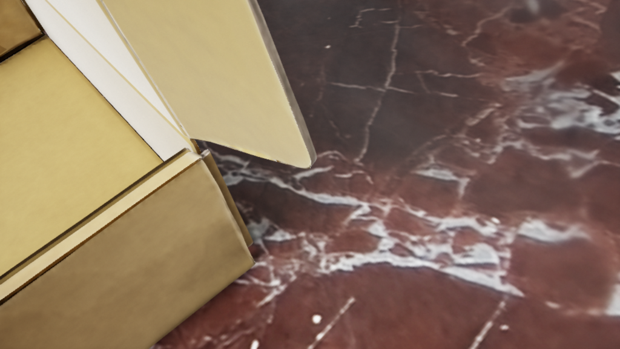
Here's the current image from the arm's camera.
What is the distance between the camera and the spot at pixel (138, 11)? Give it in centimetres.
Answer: 12.6 centimetres
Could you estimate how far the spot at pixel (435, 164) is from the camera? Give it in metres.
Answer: 0.215 metres
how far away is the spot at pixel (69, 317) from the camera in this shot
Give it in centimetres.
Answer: 16.7 centimetres
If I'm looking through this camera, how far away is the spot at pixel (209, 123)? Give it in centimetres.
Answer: 15.2 centimetres
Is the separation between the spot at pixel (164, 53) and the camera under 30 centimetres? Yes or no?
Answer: yes
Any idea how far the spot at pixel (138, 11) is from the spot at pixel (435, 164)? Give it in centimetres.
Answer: 11.7 centimetres
